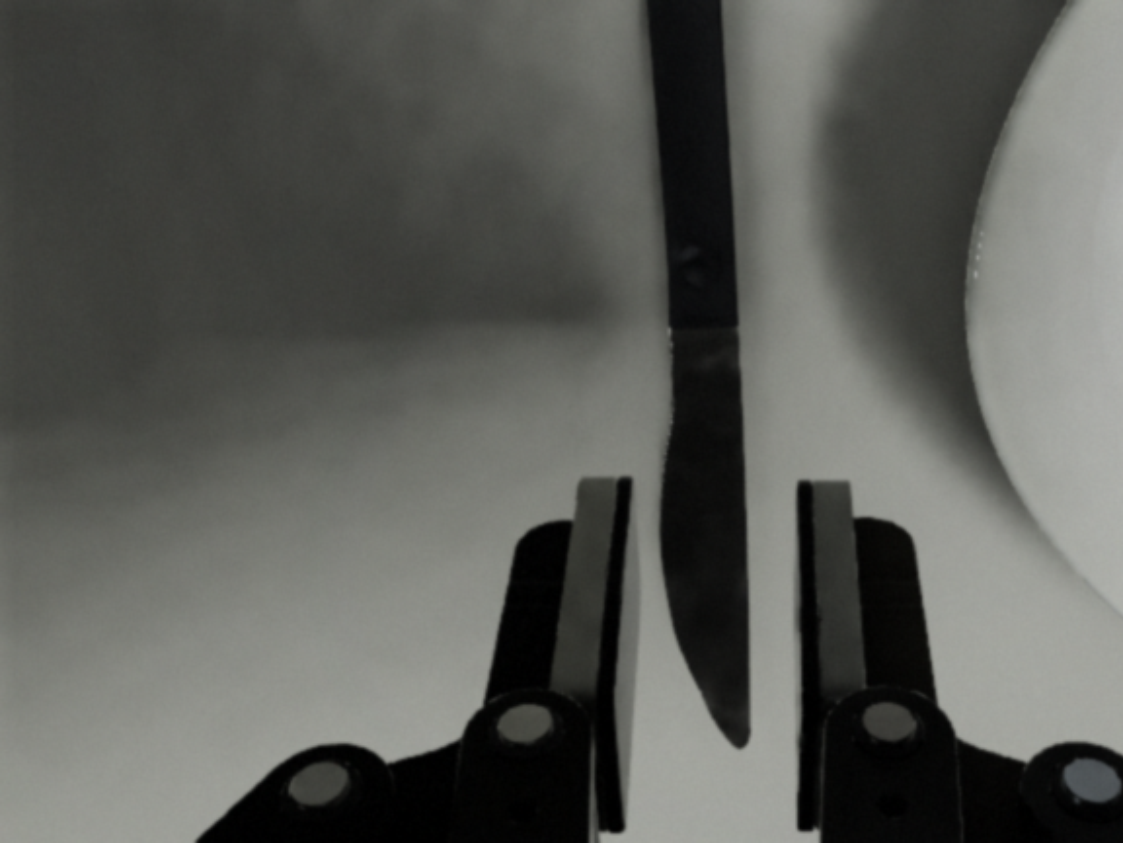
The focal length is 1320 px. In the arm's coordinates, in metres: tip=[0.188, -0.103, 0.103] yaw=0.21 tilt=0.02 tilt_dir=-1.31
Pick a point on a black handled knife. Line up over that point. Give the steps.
Black handled knife: pixel (687, 90)
Where the gripper would land: (723, 287)
Gap right in the picture: about -0.005 m
Gap up in the picture: about 0.034 m
Picture right, in the arm's axes = (cos(yaw), sin(yaw)) = (cos(0.21), sin(0.21)) = (0.978, 0.208)
Picture up, in the arm's axes = (-sin(yaw), cos(yaw)) = (-0.208, 0.978)
Move = gap right * picture right + gap up * picture up = -0.005 * (0.978, 0.208) + 0.034 * (-0.208, 0.978) = (-0.012, 0.032) m
Goal = tip + move = (0.188, -0.103) + (-0.012, 0.032) = (0.176, -0.071) m
Length of the move = sqrt((-0.012)^2 + 0.032^2) = 0.034 m
Already lined up (within 0.02 m)? 0.034 >= 0.02, so no
